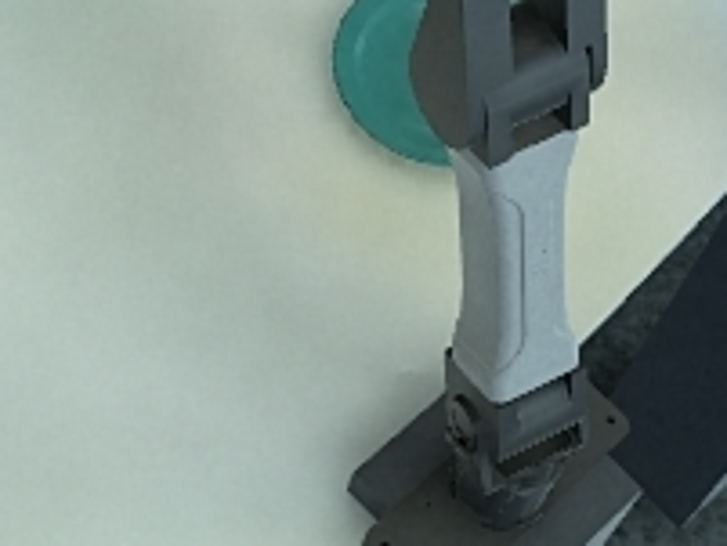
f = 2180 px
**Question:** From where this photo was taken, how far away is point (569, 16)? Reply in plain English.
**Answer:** From the viewpoint of this photo, point (569, 16) is 1.15 m away.

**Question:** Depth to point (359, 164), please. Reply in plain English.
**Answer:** The distance from the camera to point (359, 164) is 1.60 m.

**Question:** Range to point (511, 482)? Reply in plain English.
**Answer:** Point (511, 482) is at a depth of 1.39 m.

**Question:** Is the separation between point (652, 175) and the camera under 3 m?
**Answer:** Yes

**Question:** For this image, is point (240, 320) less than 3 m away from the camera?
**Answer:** Yes

